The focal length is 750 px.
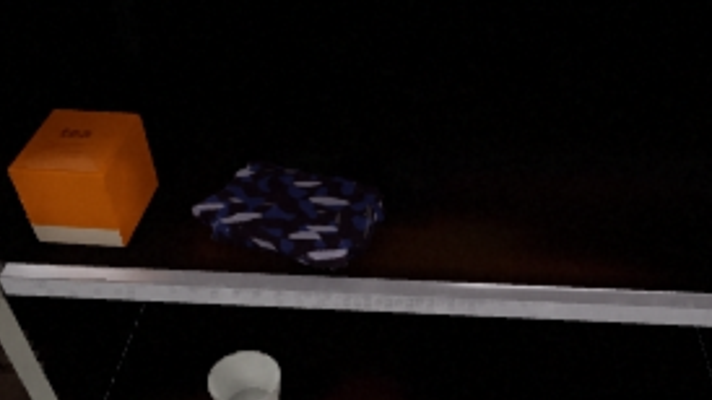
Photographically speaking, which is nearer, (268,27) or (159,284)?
(159,284)

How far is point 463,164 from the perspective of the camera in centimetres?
75.6

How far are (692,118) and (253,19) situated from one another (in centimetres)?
51.4

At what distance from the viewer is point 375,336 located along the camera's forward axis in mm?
957

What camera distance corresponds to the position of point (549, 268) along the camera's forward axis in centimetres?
63.3

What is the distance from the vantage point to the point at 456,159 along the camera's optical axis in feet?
2.506

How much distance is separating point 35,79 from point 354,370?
0.474 m

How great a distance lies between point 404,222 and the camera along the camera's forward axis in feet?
2.258

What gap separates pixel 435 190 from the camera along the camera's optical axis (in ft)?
2.375

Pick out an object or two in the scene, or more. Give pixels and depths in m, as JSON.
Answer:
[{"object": "orange box", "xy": [63, 175], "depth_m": 0.627}, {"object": "small white cup", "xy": [242, 388], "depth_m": 0.890}, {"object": "blue patterned packet", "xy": [292, 209], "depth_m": 0.672}]

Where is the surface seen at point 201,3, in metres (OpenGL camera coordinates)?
(-0.178, 0.224, -0.924)

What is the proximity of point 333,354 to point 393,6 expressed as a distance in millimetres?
425

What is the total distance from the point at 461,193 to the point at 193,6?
41.8cm

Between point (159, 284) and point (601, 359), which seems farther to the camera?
point (601, 359)

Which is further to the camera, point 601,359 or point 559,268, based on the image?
point 601,359

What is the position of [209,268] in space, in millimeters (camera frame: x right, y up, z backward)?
(-125, -61, -646)

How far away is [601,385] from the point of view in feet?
2.889

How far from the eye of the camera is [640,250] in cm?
64.7
